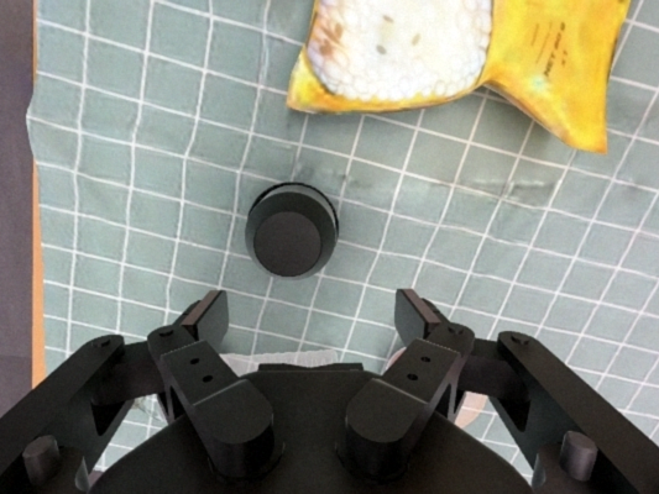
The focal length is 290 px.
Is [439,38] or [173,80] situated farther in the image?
[173,80]

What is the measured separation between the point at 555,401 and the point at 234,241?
25.3cm

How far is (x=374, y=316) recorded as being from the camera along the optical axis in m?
0.302

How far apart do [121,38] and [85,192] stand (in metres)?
0.135

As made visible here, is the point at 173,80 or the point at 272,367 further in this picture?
the point at 173,80

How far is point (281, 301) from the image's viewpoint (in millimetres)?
292

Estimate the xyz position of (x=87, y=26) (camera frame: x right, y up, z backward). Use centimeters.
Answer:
(-19.7, 17.9, -22.1)

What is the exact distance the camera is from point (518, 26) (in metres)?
0.196

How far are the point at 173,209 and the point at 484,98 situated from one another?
293 mm

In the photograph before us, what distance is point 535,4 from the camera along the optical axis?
0.198 metres

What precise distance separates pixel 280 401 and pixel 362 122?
0.779ft

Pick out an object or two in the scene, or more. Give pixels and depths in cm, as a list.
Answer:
- black tapered cylinder (292,252): 20.4 cm

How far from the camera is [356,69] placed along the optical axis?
0.203 meters

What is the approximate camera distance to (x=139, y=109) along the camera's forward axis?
238 mm

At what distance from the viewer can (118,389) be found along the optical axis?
89mm

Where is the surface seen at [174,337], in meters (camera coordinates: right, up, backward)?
(-0.053, -0.031, -0.094)

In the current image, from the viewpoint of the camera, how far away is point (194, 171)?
25.4cm

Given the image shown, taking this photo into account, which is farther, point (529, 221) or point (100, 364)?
point (529, 221)
